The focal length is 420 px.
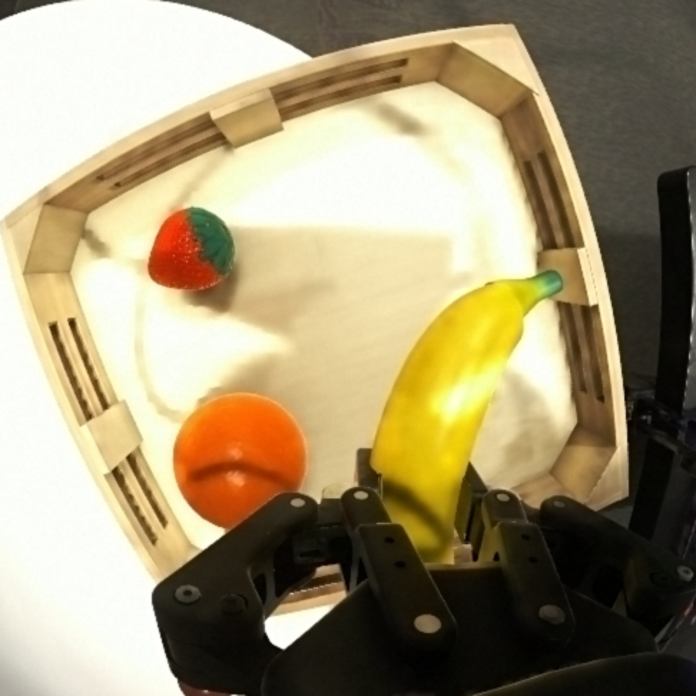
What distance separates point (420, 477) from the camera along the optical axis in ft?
0.427

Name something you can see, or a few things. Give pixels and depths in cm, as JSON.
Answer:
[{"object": "orange fruit", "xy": [241, 428], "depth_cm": 18.4}, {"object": "yellow banana", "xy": [487, 330], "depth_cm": 12.9}, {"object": "red strawberry", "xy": [201, 241], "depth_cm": 19.0}]

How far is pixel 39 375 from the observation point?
0.789ft

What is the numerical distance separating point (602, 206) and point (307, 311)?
3.537ft

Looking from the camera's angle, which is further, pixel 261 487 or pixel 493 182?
pixel 493 182

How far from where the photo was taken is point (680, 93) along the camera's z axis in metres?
0.888

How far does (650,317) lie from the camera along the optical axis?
1008mm

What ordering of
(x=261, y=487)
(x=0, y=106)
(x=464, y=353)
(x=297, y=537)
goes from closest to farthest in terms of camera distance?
(x=297, y=537)
(x=464, y=353)
(x=261, y=487)
(x=0, y=106)

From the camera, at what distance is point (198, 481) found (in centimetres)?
17.6

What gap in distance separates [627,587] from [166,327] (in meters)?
0.249

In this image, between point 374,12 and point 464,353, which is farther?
point 374,12

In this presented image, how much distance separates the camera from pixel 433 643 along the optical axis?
0.057 meters

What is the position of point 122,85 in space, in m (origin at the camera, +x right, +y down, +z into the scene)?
(-0.144, -0.176, 0.210)

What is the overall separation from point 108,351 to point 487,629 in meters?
0.251

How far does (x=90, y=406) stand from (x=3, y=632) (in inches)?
15.58

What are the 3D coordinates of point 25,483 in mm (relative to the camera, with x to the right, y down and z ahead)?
(-261, 103, 254)

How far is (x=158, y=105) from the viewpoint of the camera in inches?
8.45

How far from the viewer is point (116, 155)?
17.0 cm
